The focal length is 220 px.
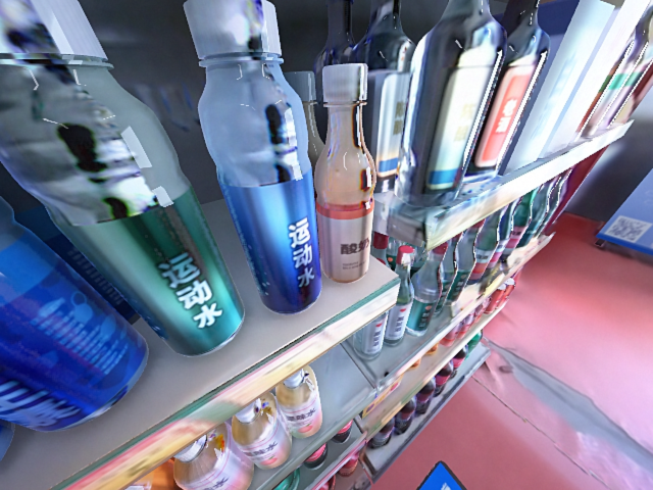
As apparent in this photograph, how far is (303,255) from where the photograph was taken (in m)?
0.169

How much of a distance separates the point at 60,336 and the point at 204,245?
0.086 meters

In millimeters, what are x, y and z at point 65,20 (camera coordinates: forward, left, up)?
(80, 97, 83)

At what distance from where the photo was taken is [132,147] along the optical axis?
0.318 ft

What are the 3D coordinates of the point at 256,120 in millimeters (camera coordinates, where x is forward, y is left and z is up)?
(109, 35, 63)

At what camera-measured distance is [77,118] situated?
8.3 centimetres

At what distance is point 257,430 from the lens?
0.271 m

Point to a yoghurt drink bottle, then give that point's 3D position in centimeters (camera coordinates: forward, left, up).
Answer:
[343, 84], at (13.9, -1.1, 10.4)

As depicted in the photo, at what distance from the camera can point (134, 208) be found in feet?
0.342

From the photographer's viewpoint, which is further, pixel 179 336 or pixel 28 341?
pixel 179 336

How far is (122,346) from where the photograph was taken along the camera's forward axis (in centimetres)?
15.2

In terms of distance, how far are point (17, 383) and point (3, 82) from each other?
13.9 centimetres

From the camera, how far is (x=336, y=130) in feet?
0.520

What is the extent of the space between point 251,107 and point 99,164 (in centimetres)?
6.9

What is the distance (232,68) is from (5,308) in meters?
0.154

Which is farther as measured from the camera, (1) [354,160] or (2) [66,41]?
(1) [354,160]

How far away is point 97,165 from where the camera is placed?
3.55 inches

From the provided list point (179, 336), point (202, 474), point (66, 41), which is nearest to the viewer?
point (66, 41)
